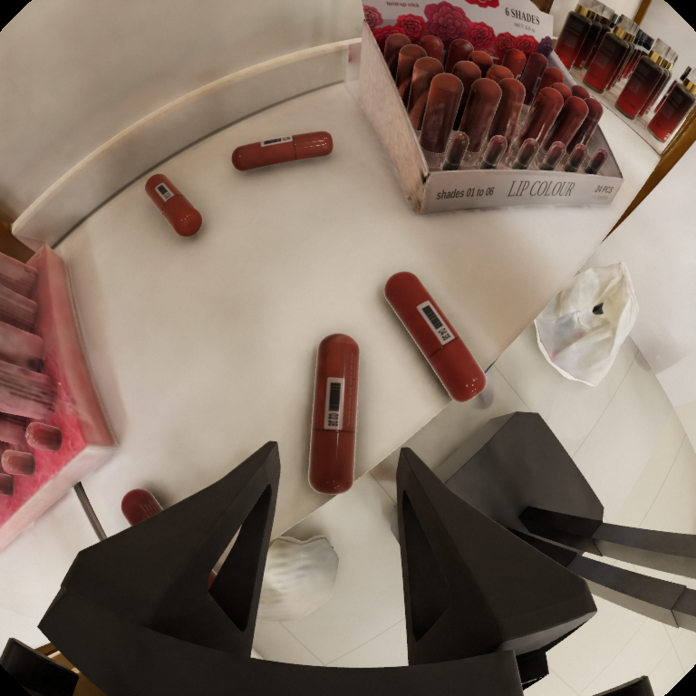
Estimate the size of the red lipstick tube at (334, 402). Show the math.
Physical size ≈ 7.6 cm
Edge pixels: (330, 494), (338, 333)
Size in pixels = sqrt((338 - 330)^2 + (494 - 333)^2) = 161 px
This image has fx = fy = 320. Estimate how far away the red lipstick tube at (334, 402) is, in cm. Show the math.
Depth = focal length * physical size / size in pixels = 320 * 7.6 / 161 = 15.1 cm
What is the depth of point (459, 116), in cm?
20.0
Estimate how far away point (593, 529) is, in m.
0.499
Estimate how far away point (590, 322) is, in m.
1.120
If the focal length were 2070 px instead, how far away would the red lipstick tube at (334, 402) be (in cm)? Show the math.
Depth = focal length * physical size / size in pixels = 2070 * 7.6 / 161 = 97.7 cm
